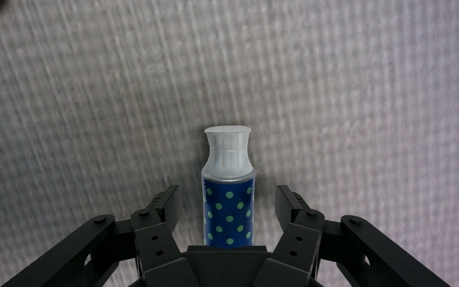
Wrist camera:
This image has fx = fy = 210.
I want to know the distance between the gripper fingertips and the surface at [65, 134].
5.3 inches
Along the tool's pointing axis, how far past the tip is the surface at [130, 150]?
0.8 inches
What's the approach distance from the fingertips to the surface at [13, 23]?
0.9 inches
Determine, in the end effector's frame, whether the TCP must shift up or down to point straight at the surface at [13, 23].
up
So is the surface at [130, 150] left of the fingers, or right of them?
left
